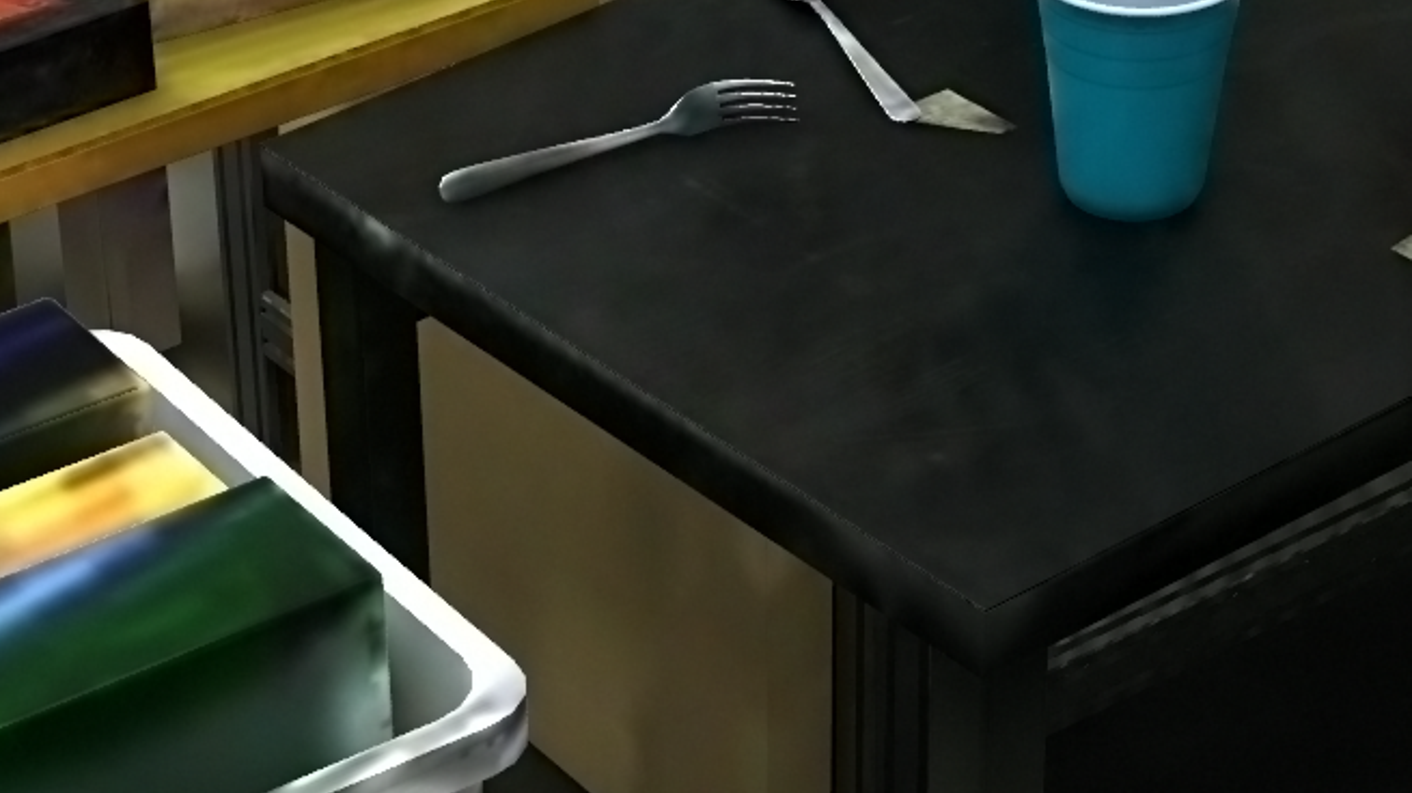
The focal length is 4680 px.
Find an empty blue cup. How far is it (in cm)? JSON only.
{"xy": [1113, 16], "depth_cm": 199.6}
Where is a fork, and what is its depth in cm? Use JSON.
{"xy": [869, 72], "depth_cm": 218.3}
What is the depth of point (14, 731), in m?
1.41
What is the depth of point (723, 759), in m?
2.78
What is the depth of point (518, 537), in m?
2.91
